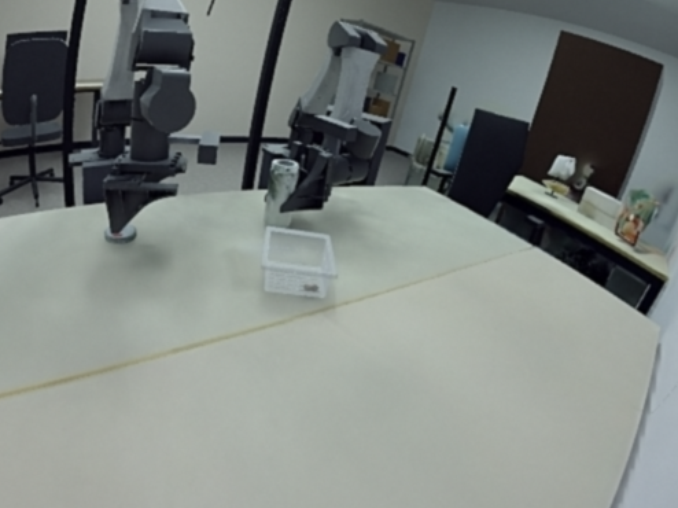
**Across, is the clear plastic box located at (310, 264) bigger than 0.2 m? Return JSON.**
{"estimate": false}

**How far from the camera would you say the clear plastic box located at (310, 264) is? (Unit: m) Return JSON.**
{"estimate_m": 0.554}

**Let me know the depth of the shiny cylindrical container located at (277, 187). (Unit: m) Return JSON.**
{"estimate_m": 0.600}

